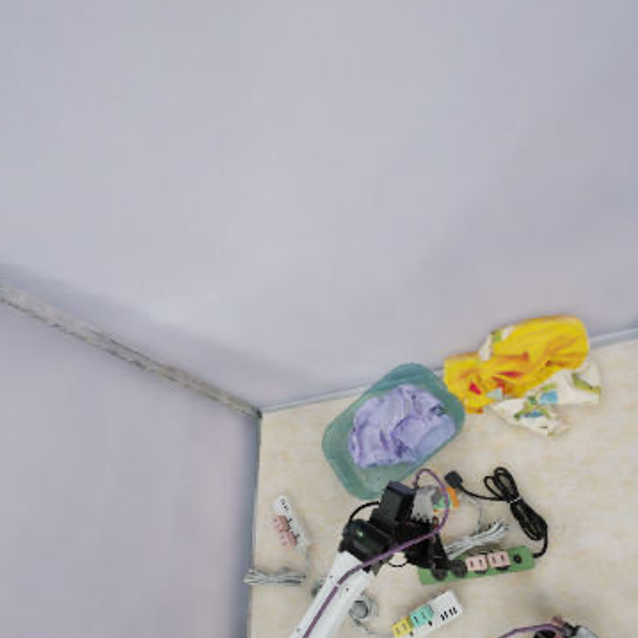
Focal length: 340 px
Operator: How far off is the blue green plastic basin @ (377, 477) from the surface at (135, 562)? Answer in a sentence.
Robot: It comes to 0.609m.
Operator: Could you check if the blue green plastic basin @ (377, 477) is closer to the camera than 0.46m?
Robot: No.
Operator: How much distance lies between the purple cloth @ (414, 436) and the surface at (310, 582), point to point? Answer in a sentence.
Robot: I'd say 0.490m.
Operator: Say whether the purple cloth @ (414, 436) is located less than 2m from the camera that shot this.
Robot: Yes.
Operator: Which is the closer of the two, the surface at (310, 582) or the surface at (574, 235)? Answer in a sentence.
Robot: Pretty sure it's the surface at (574, 235).
